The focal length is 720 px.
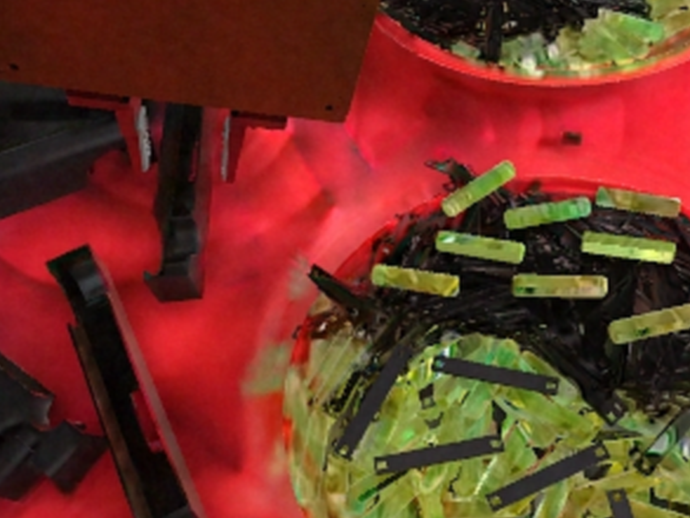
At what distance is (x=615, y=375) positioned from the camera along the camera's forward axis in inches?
10.79

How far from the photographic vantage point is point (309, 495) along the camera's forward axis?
0.957 ft

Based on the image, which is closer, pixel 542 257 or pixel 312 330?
pixel 542 257

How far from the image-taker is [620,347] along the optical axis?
280 mm

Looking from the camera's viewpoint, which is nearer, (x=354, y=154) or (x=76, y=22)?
(x=76, y=22)

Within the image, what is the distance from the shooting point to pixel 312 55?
0.317 metres

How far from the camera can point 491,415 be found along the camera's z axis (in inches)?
12.46

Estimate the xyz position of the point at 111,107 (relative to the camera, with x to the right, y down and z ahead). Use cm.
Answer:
(-10.8, -7.0, 35.1)

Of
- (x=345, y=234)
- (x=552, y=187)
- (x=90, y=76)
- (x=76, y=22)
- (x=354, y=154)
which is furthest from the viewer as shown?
(x=354, y=154)

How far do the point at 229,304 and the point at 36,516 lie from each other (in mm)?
136

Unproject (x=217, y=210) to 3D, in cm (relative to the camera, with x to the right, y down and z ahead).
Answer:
(-7.3, -2.7, 42.8)

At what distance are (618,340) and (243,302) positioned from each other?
0.198 metres

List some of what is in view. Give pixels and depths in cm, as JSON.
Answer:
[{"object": "translucent green bar", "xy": [502, 248], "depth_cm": 30.7}]

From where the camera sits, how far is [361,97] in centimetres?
46.3

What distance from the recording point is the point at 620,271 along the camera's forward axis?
0.302 metres

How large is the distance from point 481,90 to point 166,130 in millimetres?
192

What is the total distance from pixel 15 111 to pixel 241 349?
0.204 metres

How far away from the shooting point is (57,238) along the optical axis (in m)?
0.433
